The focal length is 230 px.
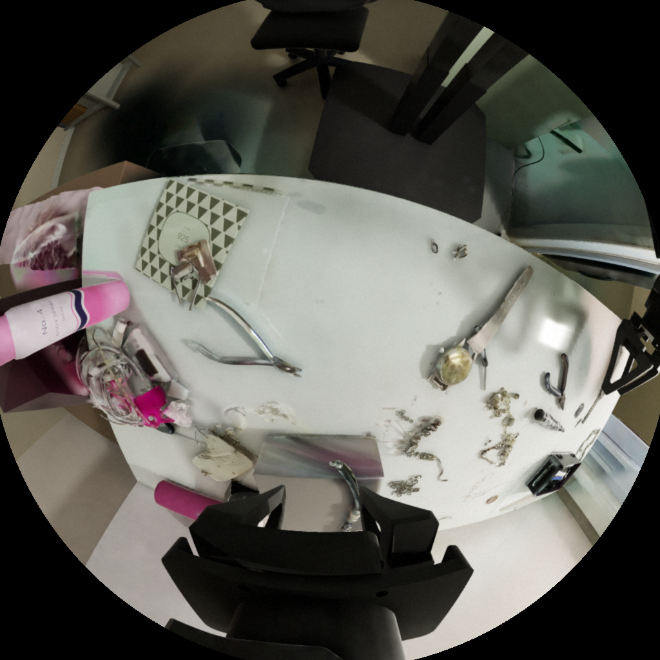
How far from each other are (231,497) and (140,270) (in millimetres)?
292

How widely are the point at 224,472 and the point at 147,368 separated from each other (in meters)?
0.157

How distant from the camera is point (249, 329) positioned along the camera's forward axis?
0.609 ft

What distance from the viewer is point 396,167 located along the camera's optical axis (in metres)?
0.597

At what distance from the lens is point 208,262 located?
17.0cm

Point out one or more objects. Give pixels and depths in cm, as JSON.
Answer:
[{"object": "triangle patterned card", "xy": [200, 213], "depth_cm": 16.0}]

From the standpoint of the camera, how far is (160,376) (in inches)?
7.90

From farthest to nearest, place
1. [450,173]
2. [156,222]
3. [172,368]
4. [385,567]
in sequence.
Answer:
[450,173] → [172,368] → [156,222] → [385,567]

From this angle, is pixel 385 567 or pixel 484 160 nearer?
pixel 385 567

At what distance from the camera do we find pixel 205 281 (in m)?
0.175

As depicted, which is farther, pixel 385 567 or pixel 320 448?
pixel 320 448

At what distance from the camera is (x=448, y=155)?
57.2 centimetres

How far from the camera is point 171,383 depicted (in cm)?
20.6

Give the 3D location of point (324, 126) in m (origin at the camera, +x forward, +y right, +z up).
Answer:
(0.552, -0.018, 0.653)

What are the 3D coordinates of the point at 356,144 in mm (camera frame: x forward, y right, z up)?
(574, 84, 585)

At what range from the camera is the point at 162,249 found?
16.8 cm

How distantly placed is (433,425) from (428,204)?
26.83 inches

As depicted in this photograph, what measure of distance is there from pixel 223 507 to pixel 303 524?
20.0 centimetres
